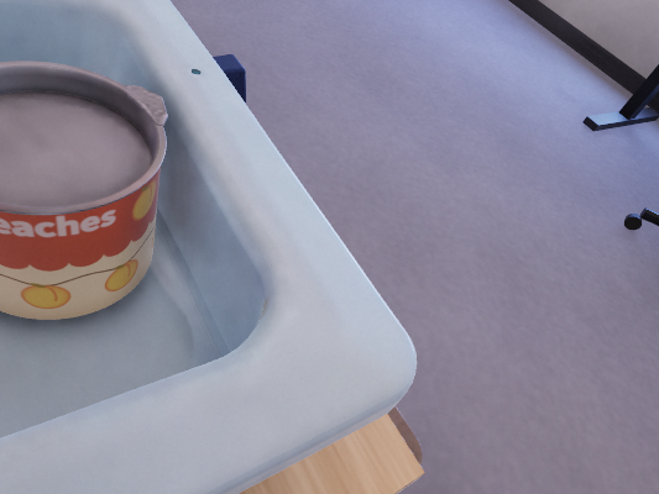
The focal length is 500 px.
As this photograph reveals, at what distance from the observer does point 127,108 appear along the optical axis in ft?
0.556

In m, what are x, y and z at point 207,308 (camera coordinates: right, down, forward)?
(-0.044, 0.022, 0.182)

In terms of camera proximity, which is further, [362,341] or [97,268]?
[97,268]

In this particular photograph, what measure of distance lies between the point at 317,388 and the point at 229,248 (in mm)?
58

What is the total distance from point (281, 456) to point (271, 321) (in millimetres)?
34

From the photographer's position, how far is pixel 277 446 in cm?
10.6

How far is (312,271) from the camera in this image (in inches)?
5.59

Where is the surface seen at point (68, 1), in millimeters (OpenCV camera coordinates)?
(-104, -98, 202)

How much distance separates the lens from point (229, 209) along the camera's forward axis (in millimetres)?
153

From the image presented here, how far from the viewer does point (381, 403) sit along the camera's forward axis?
0.398 feet

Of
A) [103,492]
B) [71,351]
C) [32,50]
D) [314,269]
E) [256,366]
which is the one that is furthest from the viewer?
[32,50]

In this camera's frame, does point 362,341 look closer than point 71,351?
Yes

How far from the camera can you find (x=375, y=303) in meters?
0.140

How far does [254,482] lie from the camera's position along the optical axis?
0.355 feet

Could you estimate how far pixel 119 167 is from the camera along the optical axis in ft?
0.517

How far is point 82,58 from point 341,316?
167 mm
